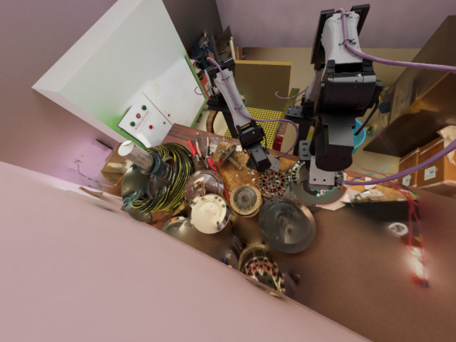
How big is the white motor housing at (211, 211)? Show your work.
Physical size ≈ 16.0 cm
Endpoints: (201, 232), (220, 195)
Size in the image = √((220 - 201)² + (232 - 195)²) = 42 px
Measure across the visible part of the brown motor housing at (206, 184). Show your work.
Physical size ≈ 18.9 cm
Endpoints: (184, 193), (221, 178)
Size in the image = √((221 - 184)² + (193 - 178)²) = 40 px
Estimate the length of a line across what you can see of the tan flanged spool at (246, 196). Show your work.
Physical size ≈ 12.4 cm
Endpoints: (240, 215), (250, 185)
Size in the image = √((250 - 240)² + (215 - 185)²) = 32 px
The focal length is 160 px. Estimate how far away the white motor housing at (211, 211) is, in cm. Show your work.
Depth = focal length · physical size / size in the image = 160 · 16.0 / 42 = 61.0 cm
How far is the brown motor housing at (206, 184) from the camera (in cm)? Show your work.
Depth = focal length · physical size / size in the image = 160 · 18.9 / 40 = 75.6 cm
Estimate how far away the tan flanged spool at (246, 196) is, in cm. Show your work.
Depth = focal length · physical size / size in the image = 160 · 12.4 / 32 = 62.0 cm
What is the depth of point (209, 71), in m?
0.506
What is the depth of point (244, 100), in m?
0.957
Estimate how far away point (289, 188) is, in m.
0.705
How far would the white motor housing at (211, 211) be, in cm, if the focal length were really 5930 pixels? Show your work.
Depth = focal length · physical size / size in the image = 5930 · 16.0 / 42 = 2259.0 cm
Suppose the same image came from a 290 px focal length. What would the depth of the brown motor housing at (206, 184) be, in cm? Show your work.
Depth = focal length · physical size / size in the image = 290 · 18.9 / 40 = 137.0 cm
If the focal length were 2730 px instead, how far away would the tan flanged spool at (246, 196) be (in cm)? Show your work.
Depth = focal length · physical size / size in the image = 2730 · 12.4 / 32 = 1057.9 cm
